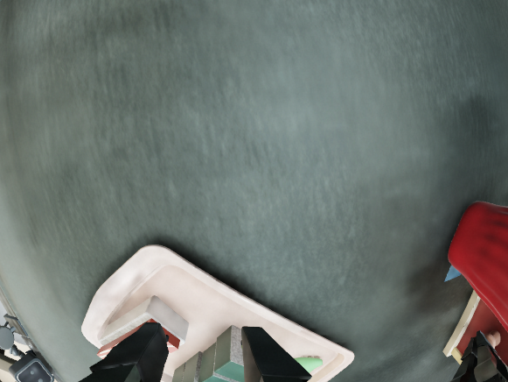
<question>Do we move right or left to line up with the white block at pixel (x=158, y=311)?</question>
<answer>Looks like left.</answer>
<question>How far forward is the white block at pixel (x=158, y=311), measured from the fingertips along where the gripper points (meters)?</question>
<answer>Approx. 0.066 m.</answer>
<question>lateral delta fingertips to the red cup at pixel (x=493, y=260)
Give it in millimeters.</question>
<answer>It comes to 190 mm right.</answer>
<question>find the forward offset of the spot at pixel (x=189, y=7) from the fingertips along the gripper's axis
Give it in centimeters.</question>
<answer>About 6.8 cm along the axis.</answer>
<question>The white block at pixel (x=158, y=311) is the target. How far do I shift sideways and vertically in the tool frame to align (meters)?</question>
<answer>Go 0.038 m left and 0.044 m down.</answer>
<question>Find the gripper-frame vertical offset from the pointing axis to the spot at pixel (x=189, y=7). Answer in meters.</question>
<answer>The gripper should go 0.157 m up.</answer>
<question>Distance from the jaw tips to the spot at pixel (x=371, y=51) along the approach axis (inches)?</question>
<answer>2.5 in forward.</answer>
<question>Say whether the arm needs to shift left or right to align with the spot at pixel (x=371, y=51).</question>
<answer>Right, I think.</answer>
